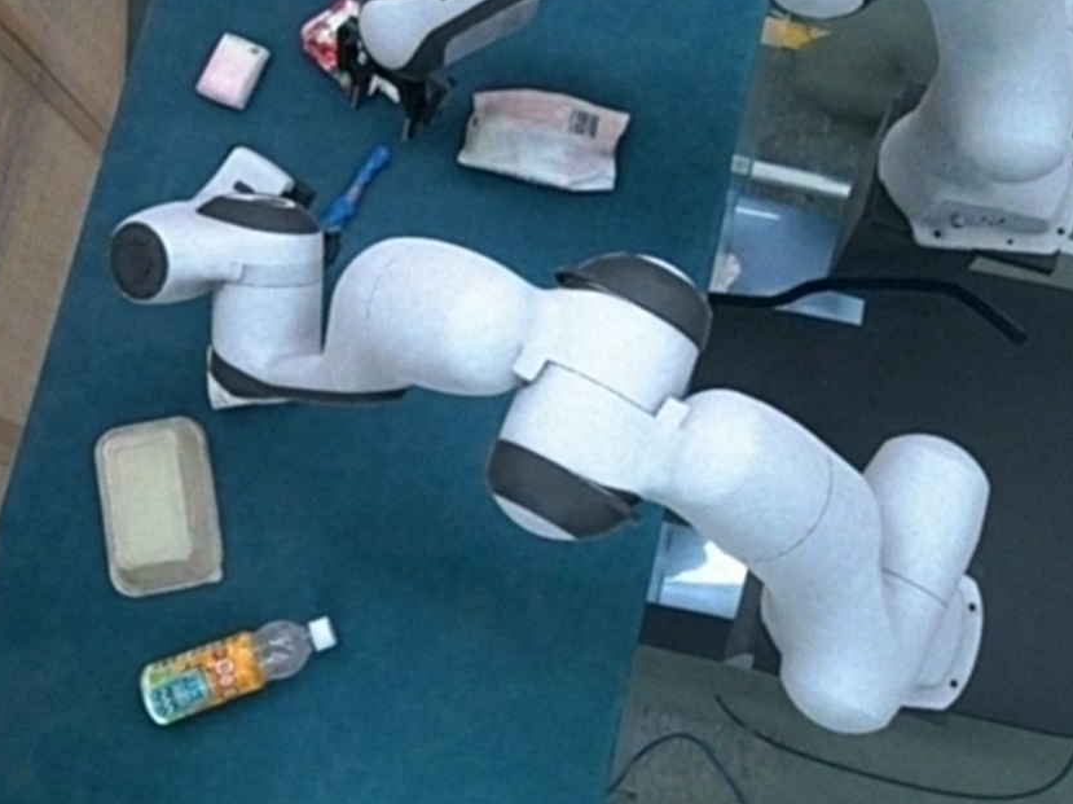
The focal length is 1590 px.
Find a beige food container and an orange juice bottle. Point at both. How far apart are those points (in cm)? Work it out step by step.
Beige food container: at (168, 532), depth ≈ 164.8 cm
Orange juice bottle: at (258, 663), depth ≈ 161.1 cm
Gap across the image ≈ 16.2 cm
Depth gap = 164.8 - 161.1 = 3.7 cm
Distance = √(gap across the image² + depth gap²) = √(16.2² + 3.7²) = 16.6 cm
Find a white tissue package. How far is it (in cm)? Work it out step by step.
Location: (564, 126)
Opposite edges: (469, 120), (614, 155)
Size in the image = √((614 - 469)² + (155 - 120)²) = 149 px
Real size ≈ 16.8 cm
Depth = focal length · real size / size in the image = 1590 · 16.8 / 149 = 179.3 cm
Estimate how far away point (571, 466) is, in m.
1.11
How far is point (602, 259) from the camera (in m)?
1.16
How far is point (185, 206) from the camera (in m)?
1.42
